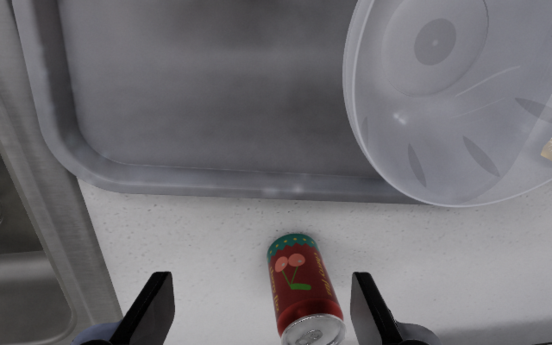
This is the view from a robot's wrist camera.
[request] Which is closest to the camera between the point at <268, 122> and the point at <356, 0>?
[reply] point at <356, 0>
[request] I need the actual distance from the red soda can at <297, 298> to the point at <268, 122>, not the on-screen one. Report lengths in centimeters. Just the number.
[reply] 14.8
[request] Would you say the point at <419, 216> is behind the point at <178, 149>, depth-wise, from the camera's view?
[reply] Yes
